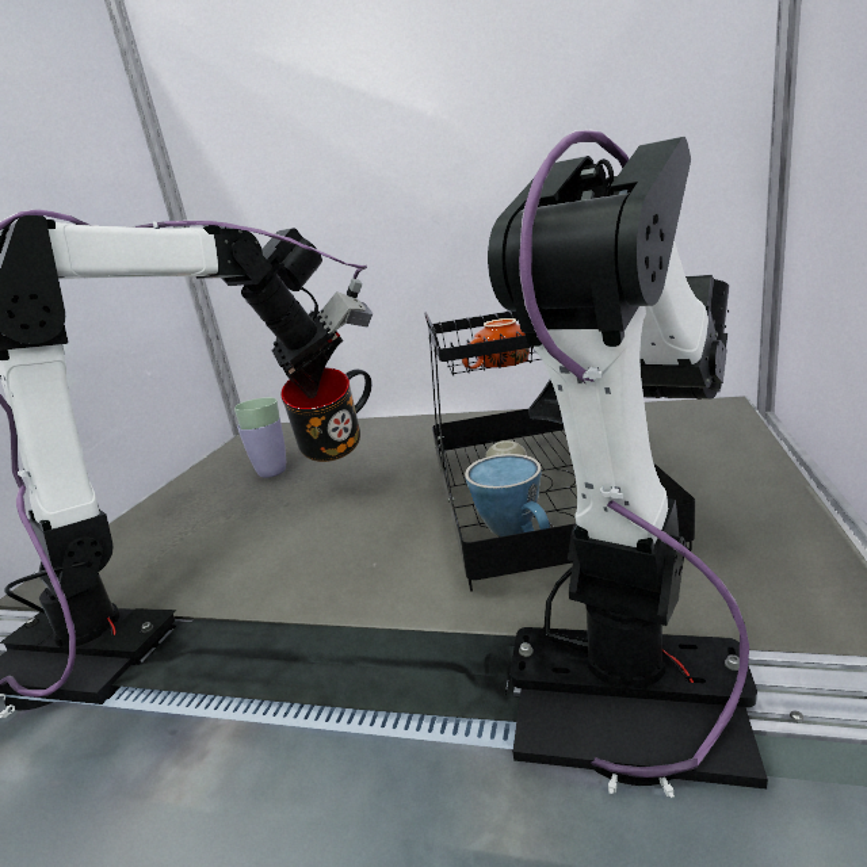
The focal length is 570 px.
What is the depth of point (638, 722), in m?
0.458
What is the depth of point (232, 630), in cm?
66.4
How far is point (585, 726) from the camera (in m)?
0.461
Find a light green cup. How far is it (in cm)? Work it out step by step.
Location: (262, 412)
Edges: (237, 418), (278, 407)
Size in the image = √((278 − 237)² + (418 − 407)²) = 42 px
Real size ≈ 7.6 cm
Distance from the camera = focal length × real size ÷ size in the image = 570 × 7.6 ÷ 42 = 103.1 cm
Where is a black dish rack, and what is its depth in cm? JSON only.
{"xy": [512, 556], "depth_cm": 64.3}
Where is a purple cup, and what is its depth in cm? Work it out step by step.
Location: (271, 457)
Edges: (246, 452), (284, 445)
Size in the image = √((284 − 246)² + (452 − 445)²) = 39 px
Real size ≈ 6.9 cm
Distance from the camera = focal length × real size ÷ size in the image = 570 × 6.9 ÷ 39 = 100.8 cm
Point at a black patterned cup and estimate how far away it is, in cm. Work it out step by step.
Location: (325, 426)
Edges: (322, 376), (348, 453)
Size in the image = √((348 − 322)² + (453 − 376)²) = 81 px
Real size ≈ 13.2 cm
Distance from the camera = focal length × real size ÷ size in the image = 570 × 13.2 ÷ 81 = 92.9 cm
